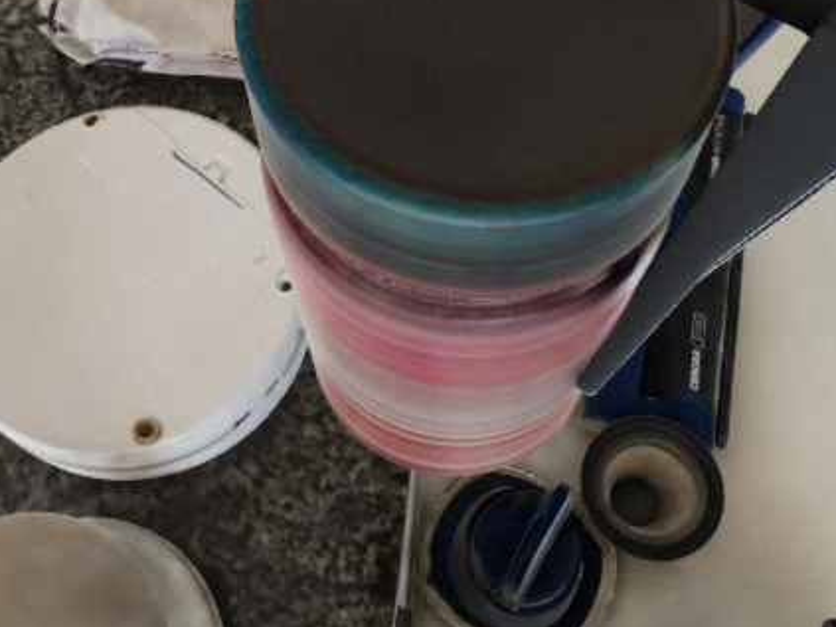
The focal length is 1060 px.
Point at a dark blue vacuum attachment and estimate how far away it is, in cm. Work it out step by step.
Location: (491, 546)
Edge pixels: (428, 516), (608, 606)
Span in pixels = √((608 − 428)² + (606 − 516)²) = 201 px
Physical span ≈ 10.1 cm
Depth = focal length × physical span ÷ span in pixels = 1060 × 10.1 ÷ 201 = 53.3 cm
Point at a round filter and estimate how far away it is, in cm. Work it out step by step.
Location: (635, 483)
Edge pixels: (604, 536), (700, 441)
Span in pixels = √((700 − 604)² + (536 − 441)²) = 135 px
Physical span ≈ 7.0 cm
Depth = focal length × physical span ÷ span in pixels = 1060 × 7.0 ÷ 135 = 55.0 cm
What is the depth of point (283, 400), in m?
0.46
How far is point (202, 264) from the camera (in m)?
0.44
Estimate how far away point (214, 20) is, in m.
0.53
